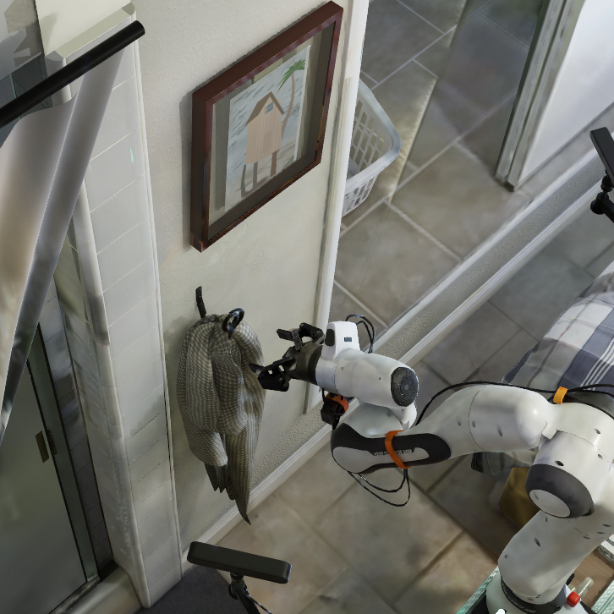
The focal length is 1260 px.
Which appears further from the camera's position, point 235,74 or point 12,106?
point 235,74

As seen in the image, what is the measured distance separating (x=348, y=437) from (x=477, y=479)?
1.44 m

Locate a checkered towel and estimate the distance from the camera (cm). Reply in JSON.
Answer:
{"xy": [208, 360], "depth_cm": 237.1}

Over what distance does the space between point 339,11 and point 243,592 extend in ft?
3.19

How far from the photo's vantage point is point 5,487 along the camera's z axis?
2.46 metres

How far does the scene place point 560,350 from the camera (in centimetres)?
311.0

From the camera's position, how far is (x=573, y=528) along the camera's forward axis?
2099mm

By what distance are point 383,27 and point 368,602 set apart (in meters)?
1.77

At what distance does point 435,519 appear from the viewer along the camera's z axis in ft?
11.42

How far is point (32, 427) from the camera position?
2.38m

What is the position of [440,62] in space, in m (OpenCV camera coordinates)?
(0.412, -0.757, 3.894)

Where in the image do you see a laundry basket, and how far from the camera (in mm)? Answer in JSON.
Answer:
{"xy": [352, 194], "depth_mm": 3436}

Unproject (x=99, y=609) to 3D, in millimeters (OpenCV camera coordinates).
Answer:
(-518, 754, 3144)

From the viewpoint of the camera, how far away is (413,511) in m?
3.49

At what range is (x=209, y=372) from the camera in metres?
2.38

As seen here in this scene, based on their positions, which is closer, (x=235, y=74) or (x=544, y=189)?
(x=235, y=74)

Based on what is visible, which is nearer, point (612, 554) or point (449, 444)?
point (449, 444)

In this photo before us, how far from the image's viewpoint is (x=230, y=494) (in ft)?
9.71

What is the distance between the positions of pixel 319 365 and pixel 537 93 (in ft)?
4.53
